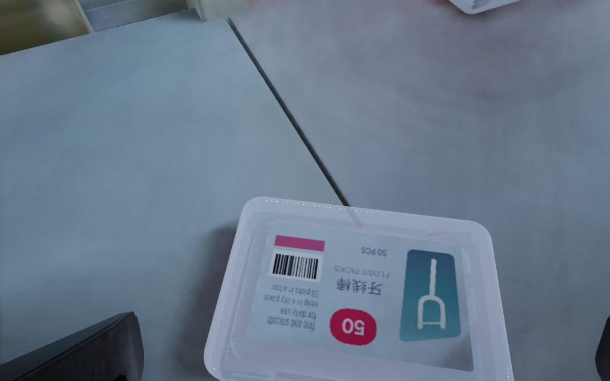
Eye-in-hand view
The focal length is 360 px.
<question>Less than 5.8 centimeters from the camera: is that where the spot at pixel (392, 318) is? True or false?</question>
<answer>False</answer>
<question>Give the 3D distance separating the spot at pixel (308, 249) and the spot at pixel (16, 40).</question>
<answer>23.7 centimeters</answer>
<question>Could you estimate how far the spot at pixel (103, 372) is from the camera?</question>
<answer>6.1 centimeters</answer>
